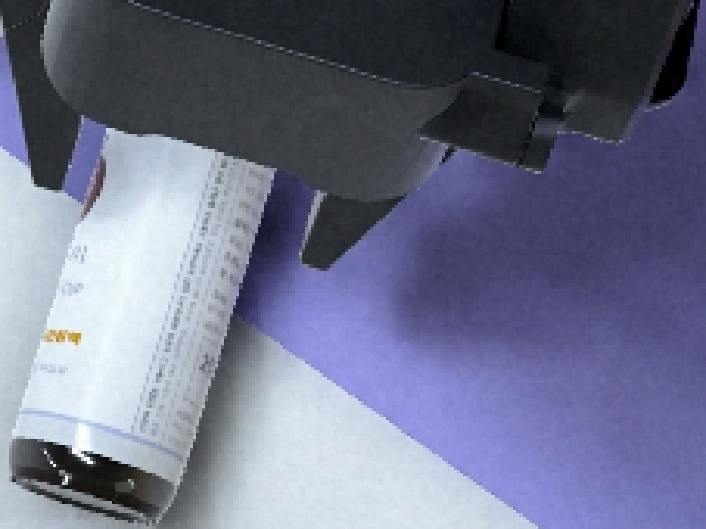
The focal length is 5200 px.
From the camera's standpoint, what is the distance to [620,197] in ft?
2.42

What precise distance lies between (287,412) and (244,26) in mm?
174

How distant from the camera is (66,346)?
0.71 meters

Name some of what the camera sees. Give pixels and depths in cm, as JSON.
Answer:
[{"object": "white bottle", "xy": [107, 368], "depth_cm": 70.3}]

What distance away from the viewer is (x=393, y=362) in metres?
0.73

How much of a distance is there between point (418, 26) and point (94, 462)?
0.15 m

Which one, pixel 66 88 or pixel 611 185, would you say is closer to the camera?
pixel 66 88

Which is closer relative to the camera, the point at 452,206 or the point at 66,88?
the point at 66,88

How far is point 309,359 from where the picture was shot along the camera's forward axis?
72.9cm

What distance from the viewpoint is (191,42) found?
1.854ft

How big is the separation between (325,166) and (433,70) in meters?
0.03

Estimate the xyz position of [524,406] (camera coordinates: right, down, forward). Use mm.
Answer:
(24, 20, 732)

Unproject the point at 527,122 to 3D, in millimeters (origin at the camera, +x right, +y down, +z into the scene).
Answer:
(19, -16, 571)

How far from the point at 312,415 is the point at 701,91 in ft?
0.24

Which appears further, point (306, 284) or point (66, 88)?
point (306, 284)

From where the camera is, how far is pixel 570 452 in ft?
2.40

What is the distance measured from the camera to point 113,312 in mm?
704

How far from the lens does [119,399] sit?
702 millimetres
